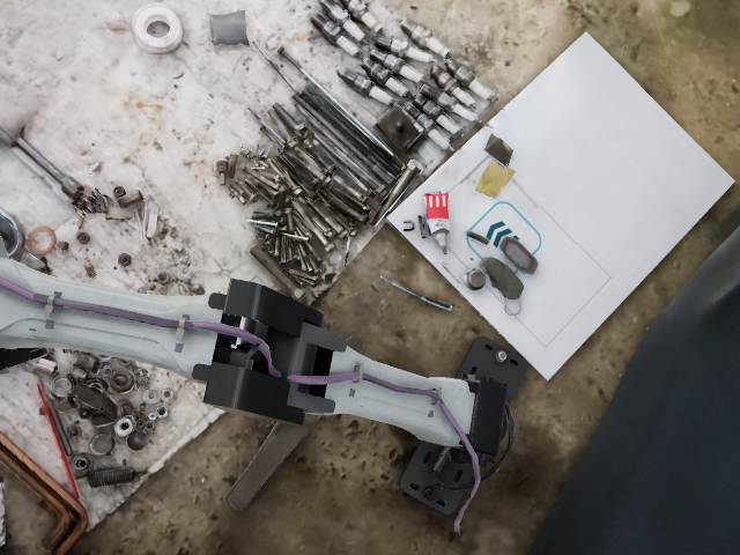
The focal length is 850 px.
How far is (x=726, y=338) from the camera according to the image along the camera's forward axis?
925 millimetres

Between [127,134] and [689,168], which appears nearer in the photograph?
[127,134]

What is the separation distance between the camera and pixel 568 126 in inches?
41.66

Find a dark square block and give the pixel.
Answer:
[401, 124]

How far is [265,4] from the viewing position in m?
1.04

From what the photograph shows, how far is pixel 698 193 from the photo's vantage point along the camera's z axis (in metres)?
1.07

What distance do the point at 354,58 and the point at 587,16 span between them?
0.32 m

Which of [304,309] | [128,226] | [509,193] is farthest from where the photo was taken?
[509,193]

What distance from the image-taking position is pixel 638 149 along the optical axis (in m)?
1.07

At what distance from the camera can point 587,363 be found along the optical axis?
1.02m

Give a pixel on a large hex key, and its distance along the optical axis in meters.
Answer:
(65, 547), 0.884 meters

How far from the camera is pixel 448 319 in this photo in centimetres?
100.1

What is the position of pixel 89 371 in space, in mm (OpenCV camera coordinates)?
(-306, 103, 929)

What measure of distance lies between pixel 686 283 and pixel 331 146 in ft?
1.53

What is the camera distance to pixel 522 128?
3.435 feet

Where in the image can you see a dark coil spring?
(125, 473)

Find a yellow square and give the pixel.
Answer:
(495, 182)

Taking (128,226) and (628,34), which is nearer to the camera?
(128,226)

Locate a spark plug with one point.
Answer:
(357, 8)

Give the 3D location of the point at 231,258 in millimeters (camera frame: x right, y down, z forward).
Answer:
(-159, -22, 976)

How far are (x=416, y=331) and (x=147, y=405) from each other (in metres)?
0.31

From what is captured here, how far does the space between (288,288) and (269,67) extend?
0.899 ft

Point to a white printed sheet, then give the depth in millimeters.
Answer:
(593, 234), 1040 millimeters
